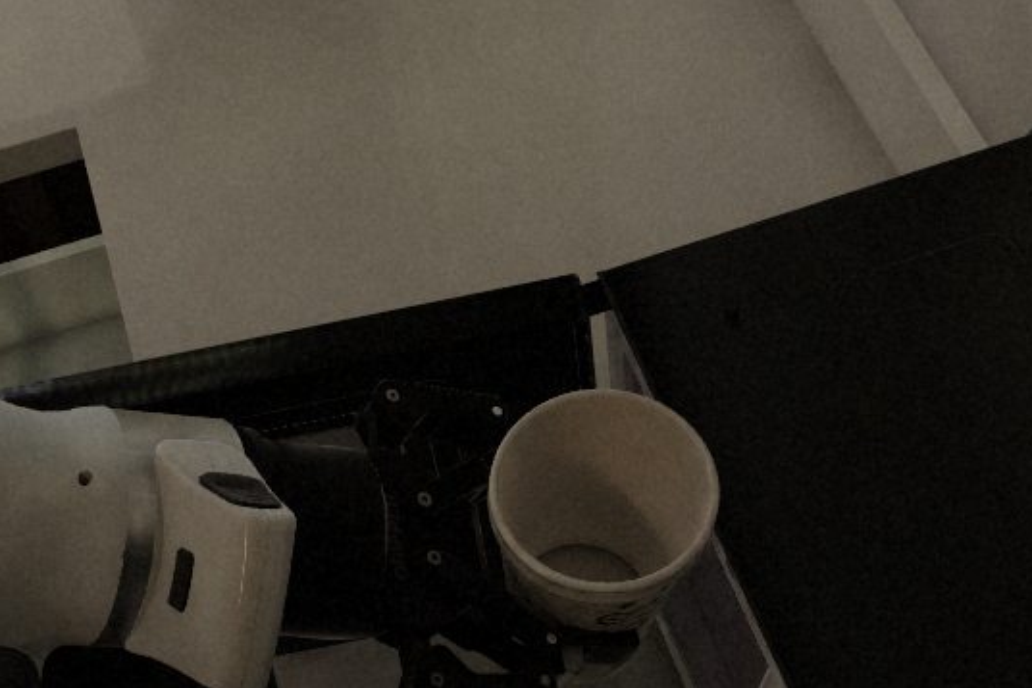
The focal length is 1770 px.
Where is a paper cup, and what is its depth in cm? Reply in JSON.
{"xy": [599, 515], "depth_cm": 76.9}
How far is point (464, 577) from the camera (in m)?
0.687
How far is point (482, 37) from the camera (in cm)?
148.3
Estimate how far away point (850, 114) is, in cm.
138.8
